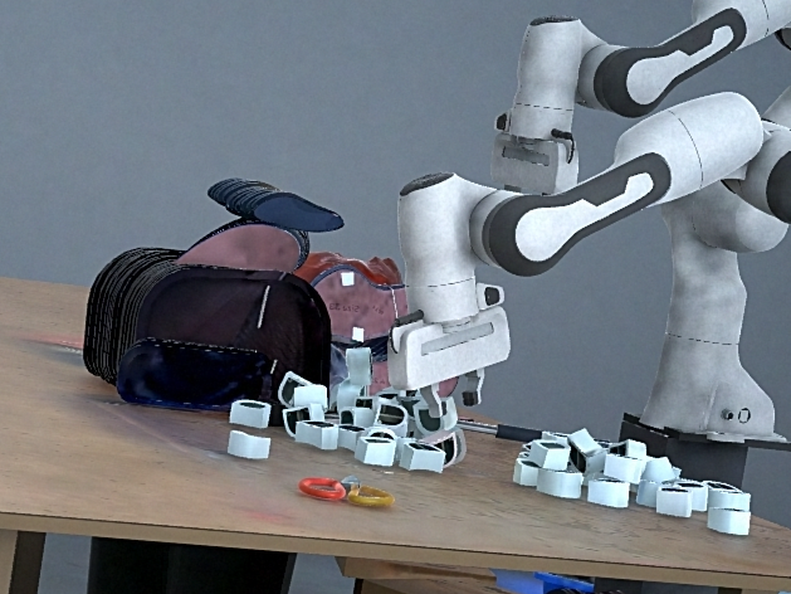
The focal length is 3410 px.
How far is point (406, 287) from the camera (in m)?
4.271
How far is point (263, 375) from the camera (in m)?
4.536
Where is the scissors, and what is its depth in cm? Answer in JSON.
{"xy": [340, 493], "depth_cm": 387.2}
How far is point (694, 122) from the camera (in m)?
4.291
